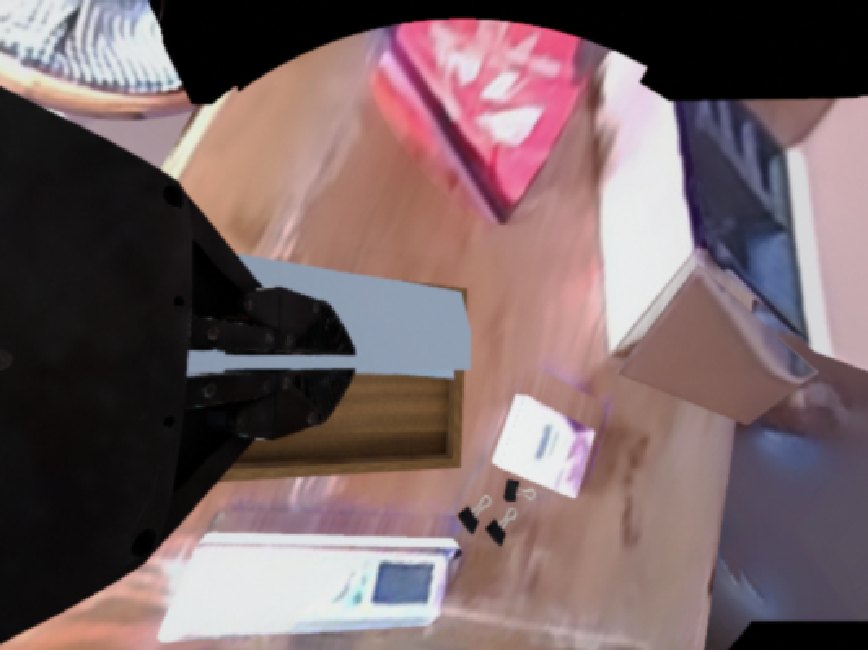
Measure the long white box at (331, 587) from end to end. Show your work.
Real span ≈ 19.8 cm
Edge pixels: (177, 587), (449, 587)
Span in pixels = 449 - 177 = 272 px
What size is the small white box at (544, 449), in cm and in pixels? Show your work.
Real span ≈ 7.2 cm
Edge pixels: (531, 480), (560, 412)
Span in pixels = sqrt((560 - 531)^2 + (480 - 412)^2) = 74 px
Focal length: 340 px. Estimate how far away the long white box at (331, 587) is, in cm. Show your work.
Depth = focal length * real span / span in pixels = 340 * 19.8 / 272 = 24.8 cm
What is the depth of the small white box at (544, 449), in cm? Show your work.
Depth = focal length * real span / span in pixels = 340 * 7.2 / 74 = 33.1 cm
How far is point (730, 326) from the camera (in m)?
0.398
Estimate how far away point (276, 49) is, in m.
0.013
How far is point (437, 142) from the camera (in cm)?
34.4
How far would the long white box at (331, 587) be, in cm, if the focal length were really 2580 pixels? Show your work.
Depth = focal length * real span / span in pixels = 2580 * 19.8 / 272 = 187.8 cm
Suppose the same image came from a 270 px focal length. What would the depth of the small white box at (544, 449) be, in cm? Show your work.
Depth = focal length * real span / span in pixels = 270 * 7.2 / 74 = 26.3 cm
